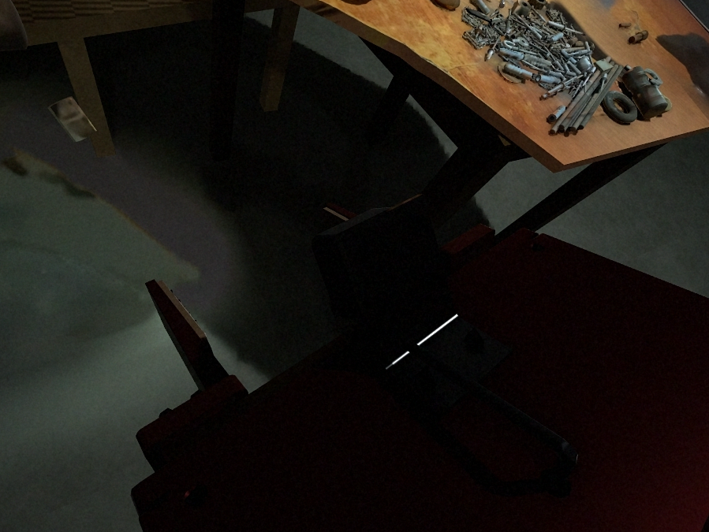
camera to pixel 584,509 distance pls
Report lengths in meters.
0.074 m.
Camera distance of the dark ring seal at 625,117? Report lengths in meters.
0.542 m.
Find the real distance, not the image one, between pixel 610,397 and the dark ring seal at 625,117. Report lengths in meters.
0.577 m.
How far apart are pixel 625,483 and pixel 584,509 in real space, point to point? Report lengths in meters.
0.010 m.
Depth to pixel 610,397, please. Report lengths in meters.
0.093 m.
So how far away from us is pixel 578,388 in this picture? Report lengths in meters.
0.095 m.
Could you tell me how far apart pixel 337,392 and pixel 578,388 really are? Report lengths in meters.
0.054 m.
